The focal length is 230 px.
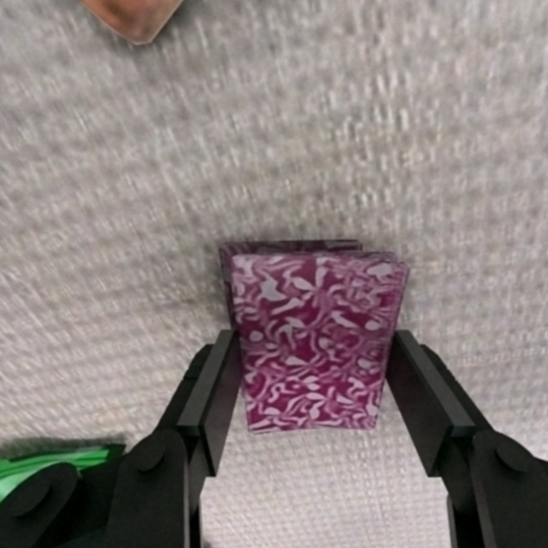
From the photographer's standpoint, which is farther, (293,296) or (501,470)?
(293,296)

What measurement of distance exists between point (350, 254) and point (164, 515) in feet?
0.239

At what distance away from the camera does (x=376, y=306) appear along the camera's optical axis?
0.256 ft

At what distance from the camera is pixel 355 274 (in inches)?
2.94

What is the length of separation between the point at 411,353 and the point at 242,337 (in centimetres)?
6.0

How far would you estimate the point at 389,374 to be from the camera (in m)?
0.087

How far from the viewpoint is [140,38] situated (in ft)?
0.192

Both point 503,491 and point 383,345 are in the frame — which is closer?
point 503,491

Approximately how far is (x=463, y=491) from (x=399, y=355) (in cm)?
3.4

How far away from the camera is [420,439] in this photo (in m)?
0.066

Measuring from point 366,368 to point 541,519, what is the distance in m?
0.055

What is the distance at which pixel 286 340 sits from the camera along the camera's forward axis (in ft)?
0.302

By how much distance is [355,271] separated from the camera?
0.243 feet

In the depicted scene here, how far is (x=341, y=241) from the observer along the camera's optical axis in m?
0.086

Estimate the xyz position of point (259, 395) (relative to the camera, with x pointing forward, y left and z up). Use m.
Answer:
(0.104, 0.003, -0.051)

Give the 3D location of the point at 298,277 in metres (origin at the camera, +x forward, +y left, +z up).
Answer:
(0.080, -0.011, -0.001)
